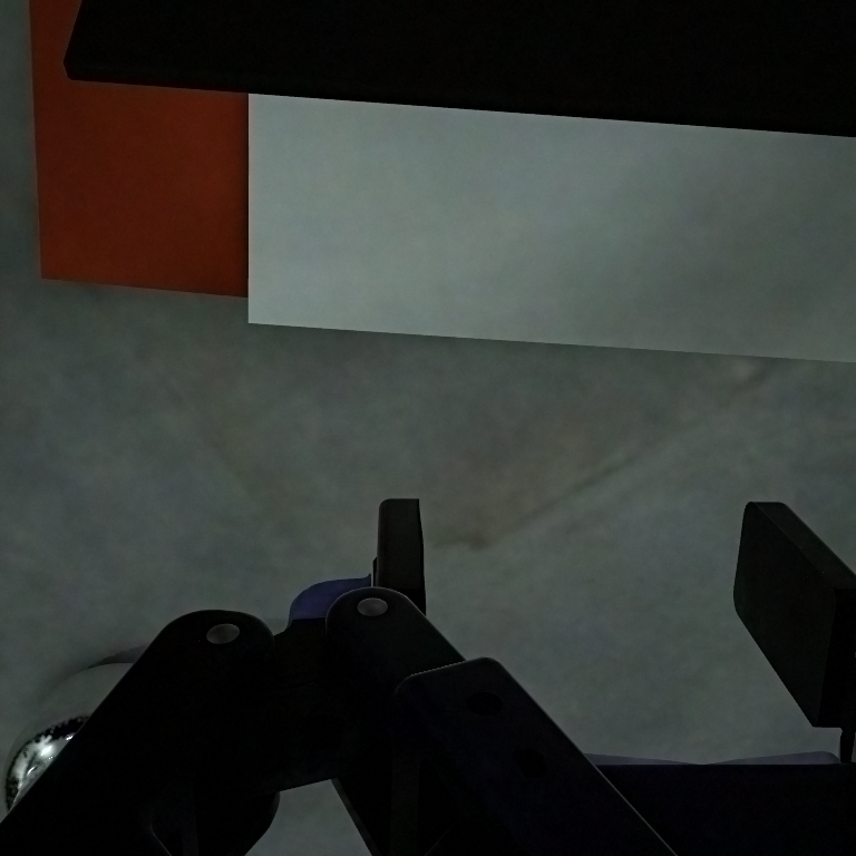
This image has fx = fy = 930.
Work out how the tool tip must move in its own frame to touch pixel (645, 743).
right: 71 millimeters, down: 186 millimeters, forward: 180 millimeters
For the fingers to point straight at pixel (113, 596), how much horizontal and vertical travel is needed?
left: 145 millimeters, down: 104 millimeters
Fingertips: closer than 100 millimeters to pixel (409, 405)? Return a boolean.
false
Distance from the jaw tips to pixel (113, 596) along the approach axis?
around 168 millimeters
